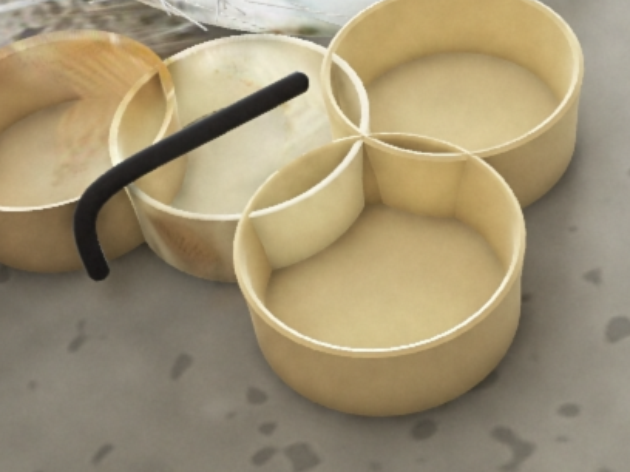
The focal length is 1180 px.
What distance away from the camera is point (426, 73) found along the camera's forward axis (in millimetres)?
815

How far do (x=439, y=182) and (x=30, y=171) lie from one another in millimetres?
284

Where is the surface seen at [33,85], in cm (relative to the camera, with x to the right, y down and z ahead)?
(-19.6, -10.5, 82.4)

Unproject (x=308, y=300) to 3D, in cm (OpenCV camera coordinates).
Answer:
(-0.4, 3.8, 70.0)

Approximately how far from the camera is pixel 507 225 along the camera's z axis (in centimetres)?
67.1

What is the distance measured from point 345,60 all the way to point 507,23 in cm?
11.3

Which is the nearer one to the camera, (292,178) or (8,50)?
(292,178)

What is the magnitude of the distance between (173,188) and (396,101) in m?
0.16

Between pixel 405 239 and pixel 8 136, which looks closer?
pixel 405 239

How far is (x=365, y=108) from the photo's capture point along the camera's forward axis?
72.4 cm

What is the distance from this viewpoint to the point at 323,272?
0.71 meters

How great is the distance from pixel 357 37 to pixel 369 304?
0.639ft

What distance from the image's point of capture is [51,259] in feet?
2.43

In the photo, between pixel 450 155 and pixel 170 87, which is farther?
pixel 170 87

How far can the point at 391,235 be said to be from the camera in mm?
725

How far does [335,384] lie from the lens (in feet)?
2.09

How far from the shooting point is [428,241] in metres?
0.72

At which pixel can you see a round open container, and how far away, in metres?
(451, 281), 0.696 metres
